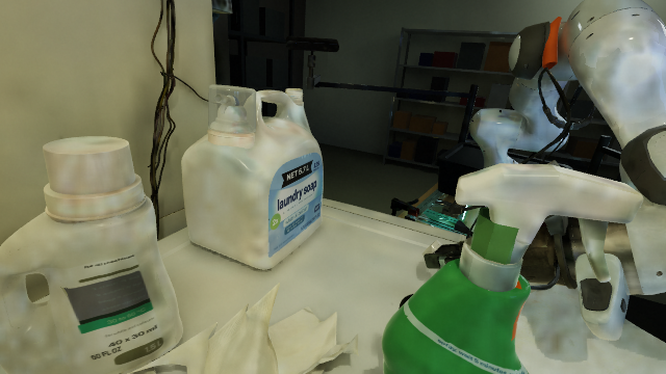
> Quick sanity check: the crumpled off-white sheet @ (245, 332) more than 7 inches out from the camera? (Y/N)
Y
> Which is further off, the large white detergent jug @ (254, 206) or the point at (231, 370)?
the large white detergent jug @ (254, 206)
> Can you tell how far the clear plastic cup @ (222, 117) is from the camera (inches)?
16.1 inches
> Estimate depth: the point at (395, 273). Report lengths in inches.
19.7 inches
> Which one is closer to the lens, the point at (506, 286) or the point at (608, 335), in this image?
the point at (506, 286)
